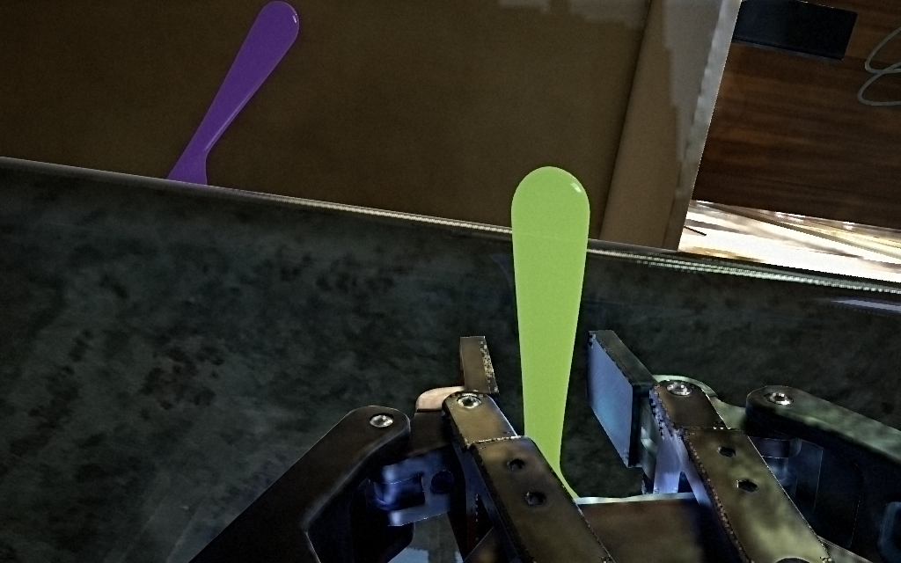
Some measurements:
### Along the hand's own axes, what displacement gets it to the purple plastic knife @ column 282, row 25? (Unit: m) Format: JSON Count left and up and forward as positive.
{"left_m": 0.104, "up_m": 0.115, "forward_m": 0.182}

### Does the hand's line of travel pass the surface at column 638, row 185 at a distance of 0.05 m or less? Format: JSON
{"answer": false}

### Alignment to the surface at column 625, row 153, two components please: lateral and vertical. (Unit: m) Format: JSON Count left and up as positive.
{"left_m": -0.083, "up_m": 0.049}

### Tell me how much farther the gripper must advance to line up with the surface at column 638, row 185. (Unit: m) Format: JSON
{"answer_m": 0.143}

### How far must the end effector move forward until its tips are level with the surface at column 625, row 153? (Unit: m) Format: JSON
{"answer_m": 0.174}

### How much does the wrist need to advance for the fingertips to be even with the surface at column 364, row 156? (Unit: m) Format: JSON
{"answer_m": 0.189}

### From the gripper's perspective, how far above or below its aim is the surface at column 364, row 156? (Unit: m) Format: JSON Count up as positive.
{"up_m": 0.047}

